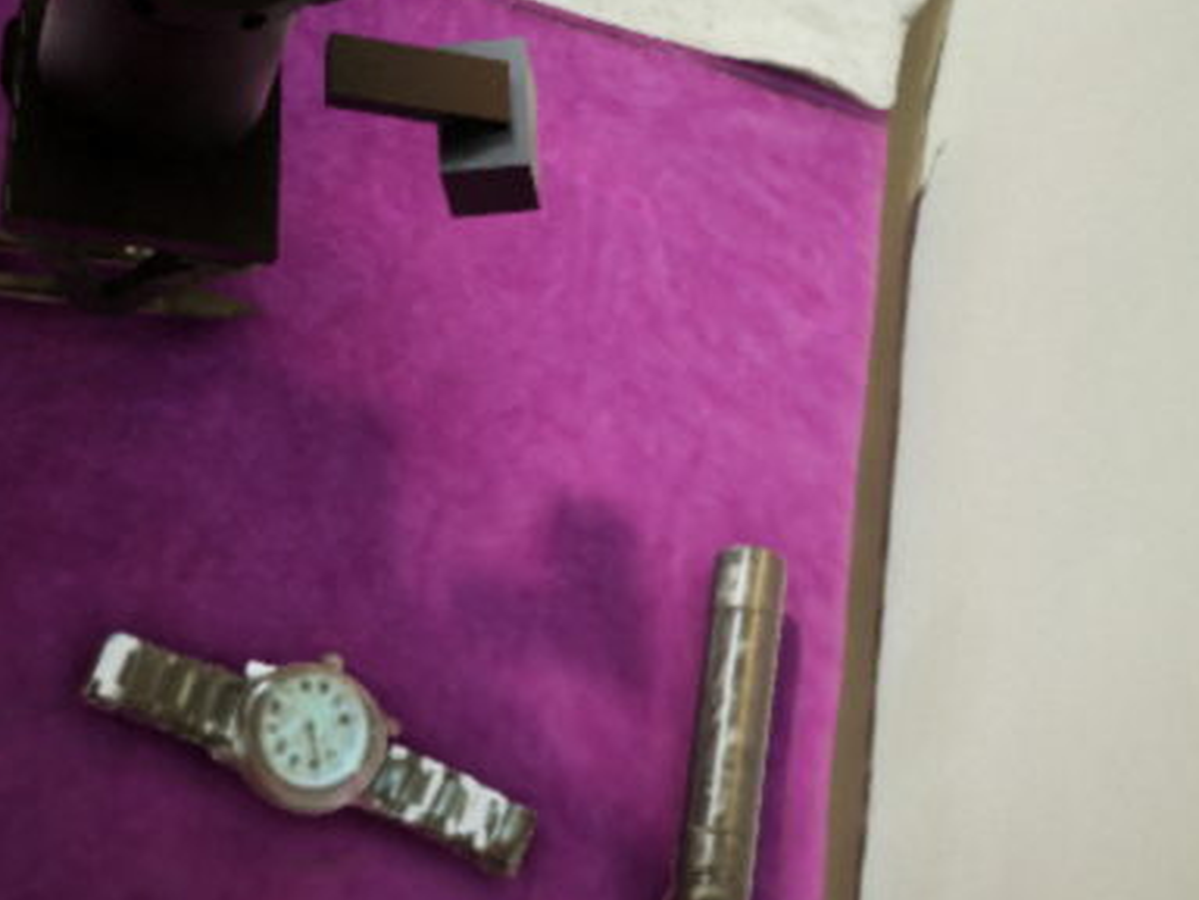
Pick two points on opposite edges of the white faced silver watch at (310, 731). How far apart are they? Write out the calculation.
True size ≈ 11.9 cm
Edge pixels: (136, 637), (524, 848)
Apparent size = sqrt((524 - 136)^2 + (848 - 637)^2) = 442 px
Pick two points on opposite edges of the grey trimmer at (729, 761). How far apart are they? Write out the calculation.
True size ≈ 2.2 cm
Edge pixels: (687, 755), (764, 767)
Apparent size = sqrt((764 - 687)^2 + (767 - 755)^2) = 78 px
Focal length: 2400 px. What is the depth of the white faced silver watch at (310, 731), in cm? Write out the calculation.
Depth = focal length * true size / apparent size = 2400 * 11.9 / 442 = 64.6 cm
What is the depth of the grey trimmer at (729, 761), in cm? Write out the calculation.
Depth = focal length * true size / apparent size = 2400 * 2.2 / 78 = 67.7 cm
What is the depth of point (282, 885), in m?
0.64
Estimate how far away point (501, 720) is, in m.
0.69
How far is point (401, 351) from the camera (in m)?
0.73
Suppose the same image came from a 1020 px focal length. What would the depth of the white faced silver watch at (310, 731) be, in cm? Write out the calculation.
Depth = focal length * true size / apparent size = 1020 * 11.9 / 442 = 27.5 cm
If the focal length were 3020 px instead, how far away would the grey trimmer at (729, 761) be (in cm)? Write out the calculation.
Depth = focal length * true size / apparent size = 3020 * 2.2 / 78 = 85.2 cm
